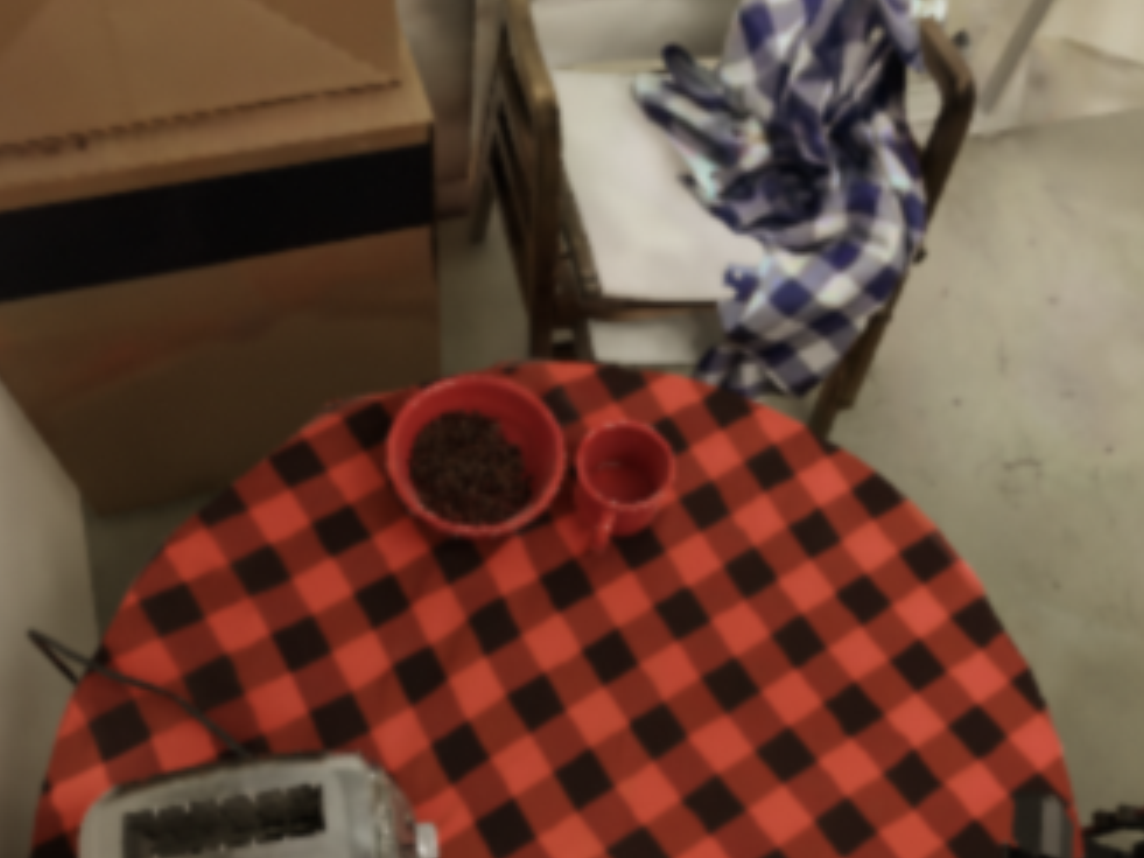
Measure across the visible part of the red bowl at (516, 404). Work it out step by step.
True size ≈ 16.4 cm
Edge pixels: (384, 455), (563, 455)
Size in the image = 563 - 384 = 179 px
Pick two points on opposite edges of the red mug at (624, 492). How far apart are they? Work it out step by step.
True size ≈ 10.8 cm
Edge pixels: (624, 421), (624, 534)
Size in the image = 534 - 421 = 113 px
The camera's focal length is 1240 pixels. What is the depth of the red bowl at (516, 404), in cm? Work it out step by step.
Distance from the camera = focal length · true size / size in the image = 1240 · 16.4 / 179 = 113.6 cm
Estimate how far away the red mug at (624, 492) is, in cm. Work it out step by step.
Distance from the camera = focal length · true size / size in the image = 1240 · 10.8 / 113 = 118.5 cm
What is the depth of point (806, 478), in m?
1.257
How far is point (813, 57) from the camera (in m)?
1.590
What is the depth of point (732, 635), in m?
1.173
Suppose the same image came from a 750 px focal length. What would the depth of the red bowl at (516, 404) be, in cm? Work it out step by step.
Distance from the camera = focal length · true size / size in the image = 750 · 16.4 / 179 = 68.7 cm
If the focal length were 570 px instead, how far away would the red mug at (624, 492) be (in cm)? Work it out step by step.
Distance from the camera = focal length · true size / size in the image = 570 · 10.8 / 113 = 54.5 cm
